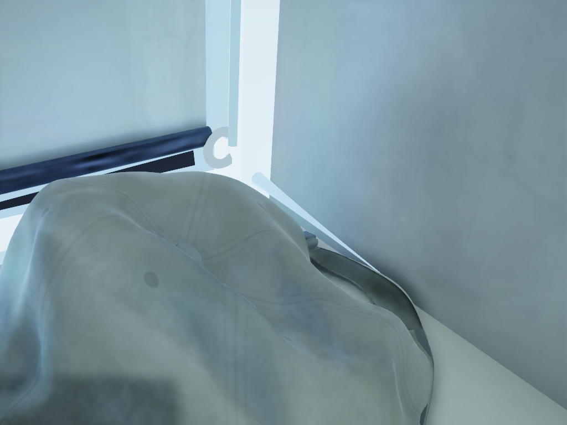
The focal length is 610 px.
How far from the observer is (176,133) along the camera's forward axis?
0.441 m

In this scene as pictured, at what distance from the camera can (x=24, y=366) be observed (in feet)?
0.764

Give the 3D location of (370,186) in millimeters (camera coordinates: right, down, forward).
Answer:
(50, -15, 355)

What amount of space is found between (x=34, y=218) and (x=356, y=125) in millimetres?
182

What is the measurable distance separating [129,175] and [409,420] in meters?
0.172

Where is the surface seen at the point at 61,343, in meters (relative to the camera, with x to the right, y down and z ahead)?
(-0.079, 0.046, 0.216)

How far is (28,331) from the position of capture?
0.232 meters

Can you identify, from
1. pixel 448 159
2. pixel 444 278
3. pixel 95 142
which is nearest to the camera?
pixel 448 159

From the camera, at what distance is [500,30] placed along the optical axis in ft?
0.860

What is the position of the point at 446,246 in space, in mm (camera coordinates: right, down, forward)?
(85, 18, 318)

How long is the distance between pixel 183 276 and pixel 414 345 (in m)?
0.118

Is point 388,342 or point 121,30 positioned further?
point 121,30

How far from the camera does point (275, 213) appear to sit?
34.2cm

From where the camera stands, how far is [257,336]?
0.217 meters

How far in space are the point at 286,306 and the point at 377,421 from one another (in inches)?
2.51

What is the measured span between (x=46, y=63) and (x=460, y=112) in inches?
9.59

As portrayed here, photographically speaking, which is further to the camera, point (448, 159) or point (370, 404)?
point (448, 159)

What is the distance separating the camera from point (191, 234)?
0.289 meters

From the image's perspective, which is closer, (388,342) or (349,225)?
(388,342)

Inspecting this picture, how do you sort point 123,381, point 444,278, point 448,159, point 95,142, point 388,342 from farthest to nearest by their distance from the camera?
1. point 95,142
2. point 444,278
3. point 448,159
4. point 388,342
5. point 123,381

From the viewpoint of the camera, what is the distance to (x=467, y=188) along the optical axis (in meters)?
0.298

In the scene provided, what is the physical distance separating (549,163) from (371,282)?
0.130m

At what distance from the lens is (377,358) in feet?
0.782
